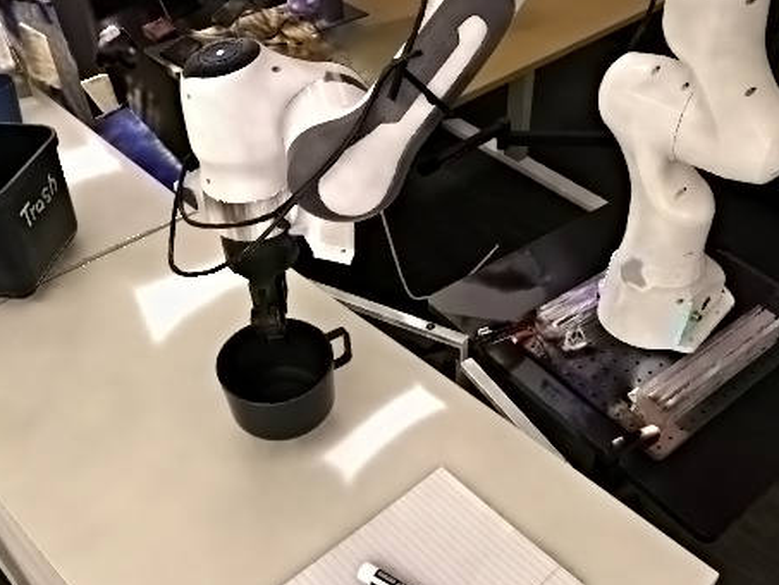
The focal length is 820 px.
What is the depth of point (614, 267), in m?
1.19
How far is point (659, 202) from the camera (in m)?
1.05
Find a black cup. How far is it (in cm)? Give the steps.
Position in the image: (263, 389)
Edges: (269, 440), (291, 318)
Span in pixels = √((291 - 269)² + (440 - 318)²) = 124 px
Actual span ≈ 14.2 cm
Distance from the camera = focal length × actual span / span in pixels = 820 × 14.2 / 124 = 93.9 cm
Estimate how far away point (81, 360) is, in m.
1.02
